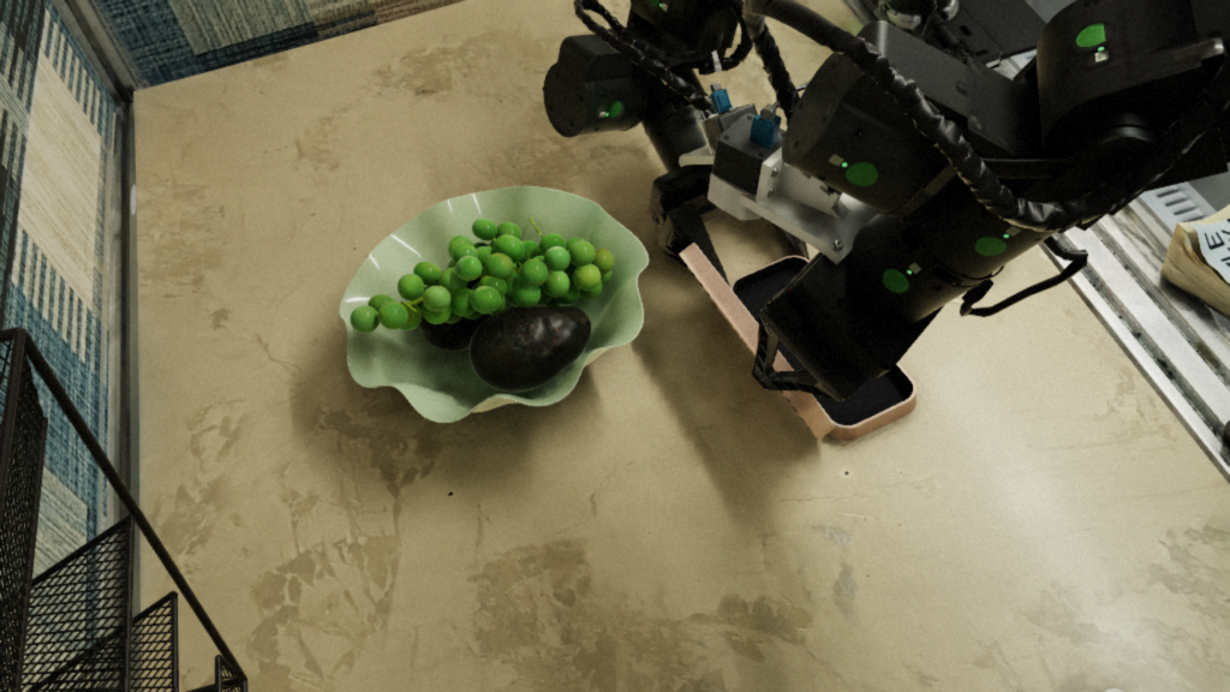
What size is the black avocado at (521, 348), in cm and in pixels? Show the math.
True span ≈ 8.4 cm
Edge pixels: (468, 350), (585, 346)
Span in pixels = √((585 − 468)² + (350 − 346)²) = 117 px
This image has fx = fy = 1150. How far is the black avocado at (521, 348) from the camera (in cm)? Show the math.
Distance from the camera = focal length × true span / span in pixels = 1150 × 8.4 / 117 = 82.6 cm
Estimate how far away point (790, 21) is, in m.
0.454
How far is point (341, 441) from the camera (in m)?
0.849
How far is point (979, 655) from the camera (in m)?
0.678
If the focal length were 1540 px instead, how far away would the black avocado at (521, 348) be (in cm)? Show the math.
Distance from the camera = focal length × true span / span in pixels = 1540 × 8.4 / 117 = 110.6 cm
